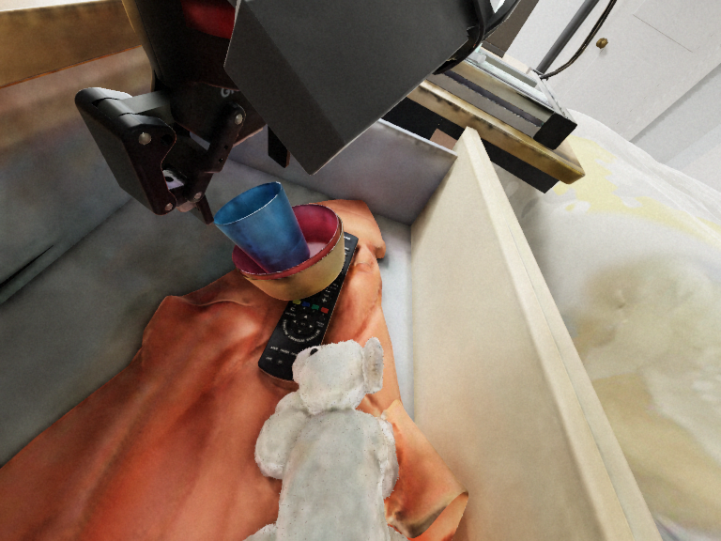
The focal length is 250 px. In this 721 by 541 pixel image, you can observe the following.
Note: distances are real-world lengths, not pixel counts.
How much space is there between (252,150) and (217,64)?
345 millimetres

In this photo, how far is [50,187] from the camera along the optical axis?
22.6cm

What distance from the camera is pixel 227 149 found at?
0.153m

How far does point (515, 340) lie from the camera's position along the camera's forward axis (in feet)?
0.606

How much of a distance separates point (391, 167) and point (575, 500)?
399 millimetres

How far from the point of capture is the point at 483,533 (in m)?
0.164

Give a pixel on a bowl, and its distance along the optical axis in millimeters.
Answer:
(316, 273), 245 millimeters

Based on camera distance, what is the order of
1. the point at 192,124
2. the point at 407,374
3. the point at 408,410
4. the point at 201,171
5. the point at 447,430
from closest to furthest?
the point at 192,124 < the point at 201,171 < the point at 447,430 < the point at 408,410 < the point at 407,374

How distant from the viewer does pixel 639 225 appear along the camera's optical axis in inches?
21.94

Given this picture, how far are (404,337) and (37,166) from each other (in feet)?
1.297

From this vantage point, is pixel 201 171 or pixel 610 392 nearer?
pixel 201 171

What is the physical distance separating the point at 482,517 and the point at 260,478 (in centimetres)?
15.3

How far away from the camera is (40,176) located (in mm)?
216

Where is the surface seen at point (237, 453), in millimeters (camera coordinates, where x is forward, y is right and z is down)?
(183, -89, 133)

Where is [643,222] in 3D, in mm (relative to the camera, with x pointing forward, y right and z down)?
(561, 633, -108)

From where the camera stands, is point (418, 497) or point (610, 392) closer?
point (418, 497)

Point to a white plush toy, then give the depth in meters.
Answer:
[313, 443], 0.156 meters

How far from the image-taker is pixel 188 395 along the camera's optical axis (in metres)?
0.204

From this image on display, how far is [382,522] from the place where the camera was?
0.126 meters
